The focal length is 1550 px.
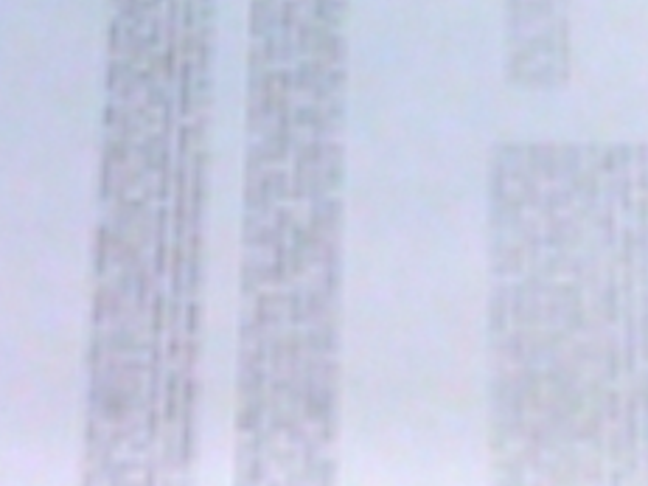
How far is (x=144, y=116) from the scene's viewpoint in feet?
0.427

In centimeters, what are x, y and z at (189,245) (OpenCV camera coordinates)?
(-1.1, 0.0, 12.8)

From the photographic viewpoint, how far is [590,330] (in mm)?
124

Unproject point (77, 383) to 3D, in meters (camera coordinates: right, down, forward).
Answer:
(-0.019, 0.011, 0.127)

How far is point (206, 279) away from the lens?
12.7cm

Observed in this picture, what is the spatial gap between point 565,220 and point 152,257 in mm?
34

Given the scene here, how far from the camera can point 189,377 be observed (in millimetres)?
126

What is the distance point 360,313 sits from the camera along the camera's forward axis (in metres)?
0.126

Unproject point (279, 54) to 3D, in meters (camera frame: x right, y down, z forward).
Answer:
(-0.004, -0.016, 0.130)

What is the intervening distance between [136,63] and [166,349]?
0.079 ft

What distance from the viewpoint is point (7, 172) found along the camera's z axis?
0.130 metres

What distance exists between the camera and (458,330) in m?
0.125

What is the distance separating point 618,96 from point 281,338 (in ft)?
0.112

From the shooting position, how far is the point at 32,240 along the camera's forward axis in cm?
12.9

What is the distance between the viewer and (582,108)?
127 mm

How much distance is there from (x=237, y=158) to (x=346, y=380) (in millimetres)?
20
